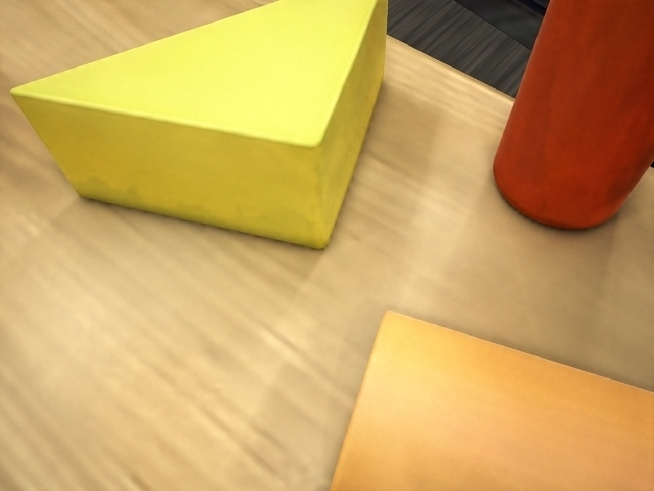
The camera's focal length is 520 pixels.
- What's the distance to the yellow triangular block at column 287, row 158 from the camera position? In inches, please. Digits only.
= 4.4
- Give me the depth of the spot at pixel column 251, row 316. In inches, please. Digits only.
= 5.0
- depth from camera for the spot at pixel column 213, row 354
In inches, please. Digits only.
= 4.8
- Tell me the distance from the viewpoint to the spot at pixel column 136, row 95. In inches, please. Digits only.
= 4.5
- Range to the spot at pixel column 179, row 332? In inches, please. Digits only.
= 4.9
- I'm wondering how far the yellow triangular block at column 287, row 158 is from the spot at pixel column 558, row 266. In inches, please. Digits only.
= 3.1
